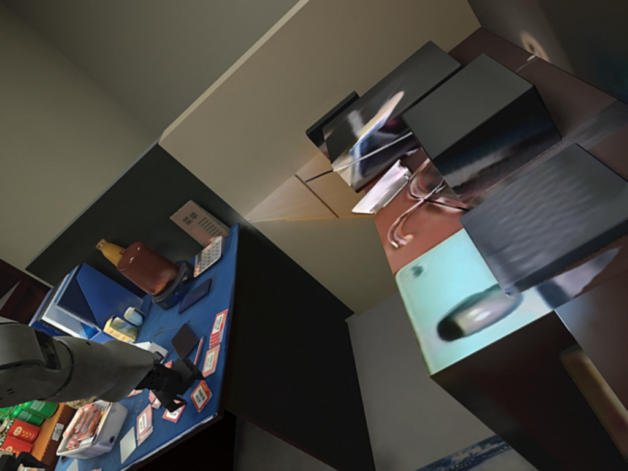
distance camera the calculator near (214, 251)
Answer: 1.68 m from the camera.
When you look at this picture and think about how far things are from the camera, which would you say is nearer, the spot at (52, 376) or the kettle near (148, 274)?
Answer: The spot at (52, 376) is closest.
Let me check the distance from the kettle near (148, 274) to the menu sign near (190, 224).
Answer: It comes to 0.25 m.
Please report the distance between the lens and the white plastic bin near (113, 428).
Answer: 1.34 m or so.
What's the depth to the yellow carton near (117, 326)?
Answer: Around 1.68 m.
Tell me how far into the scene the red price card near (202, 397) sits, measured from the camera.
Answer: Somewhere near 1.17 m.
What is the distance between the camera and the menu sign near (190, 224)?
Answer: Looks like 1.71 m.
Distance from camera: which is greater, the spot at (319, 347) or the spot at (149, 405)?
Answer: It's the spot at (319, 347).
